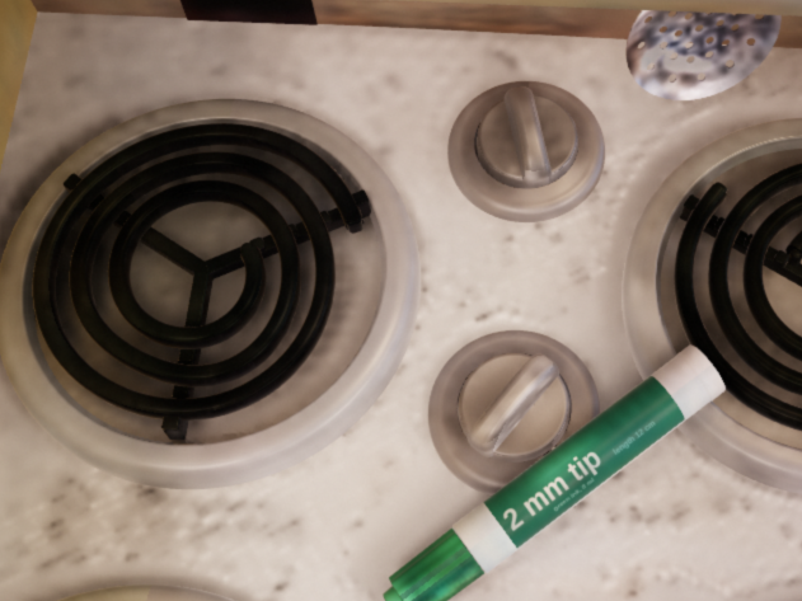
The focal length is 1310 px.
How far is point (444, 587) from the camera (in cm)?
37.7
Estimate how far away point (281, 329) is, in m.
0.41
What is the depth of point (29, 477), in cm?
40.2
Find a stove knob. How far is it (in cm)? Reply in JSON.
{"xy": [503, 417], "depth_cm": 39.6}
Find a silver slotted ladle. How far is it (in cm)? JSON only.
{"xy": [751, 56], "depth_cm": 41.3}
